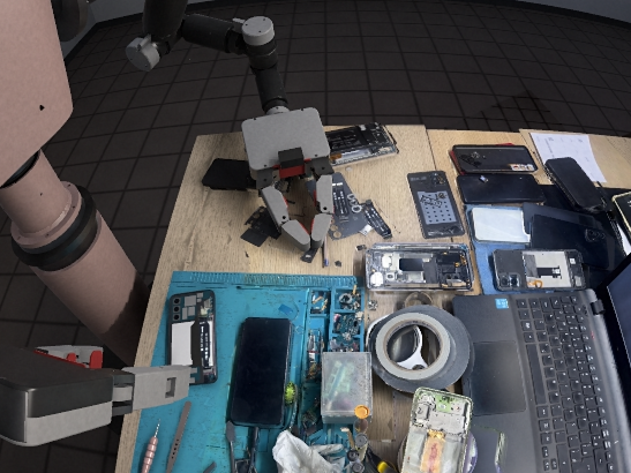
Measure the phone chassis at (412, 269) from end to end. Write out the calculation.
Physical size: about 16.6 cm
Edge pixels: (365, 269), (469, 269)
Size in the image = 469 - 365 = 104 px
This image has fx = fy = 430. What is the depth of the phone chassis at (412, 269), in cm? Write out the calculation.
Depth = focal length * physical size / size in the image = 430 * 16.6 / 104 = 68.6 cm
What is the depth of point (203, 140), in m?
0.921
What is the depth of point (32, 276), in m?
1.700
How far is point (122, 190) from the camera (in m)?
1.957
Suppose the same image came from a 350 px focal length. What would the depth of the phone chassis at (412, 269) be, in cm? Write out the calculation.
Depth = focal length * physical size / size in the image = 350 * 16.6 / 104 = 55.9 cm
